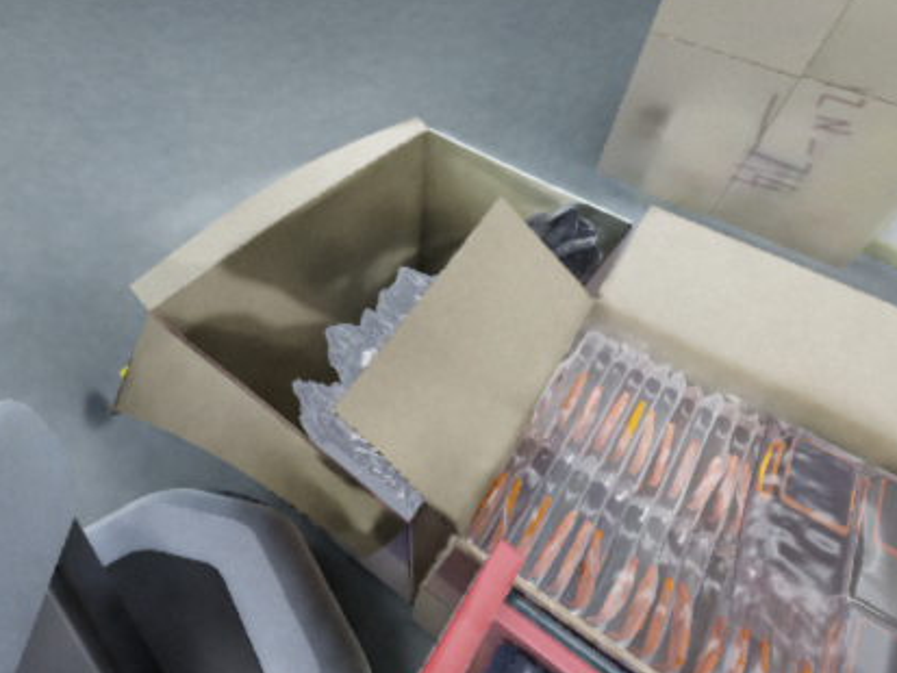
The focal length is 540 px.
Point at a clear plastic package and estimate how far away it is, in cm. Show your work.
Position in the image: (817, 528)
Edge pixels: (786, 657), (806, 432)
Size in pixels = sqrt((806 - 786)^2 + (657 - 432)^2) = 226 px
True size: about 21.7 cm
Distance from the camera = focal length * true size / size in pixels = 540 * 21.7 / 226 = 51.8 cm
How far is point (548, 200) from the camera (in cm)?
84.6
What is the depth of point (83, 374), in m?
1.204
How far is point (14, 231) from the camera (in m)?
1.462
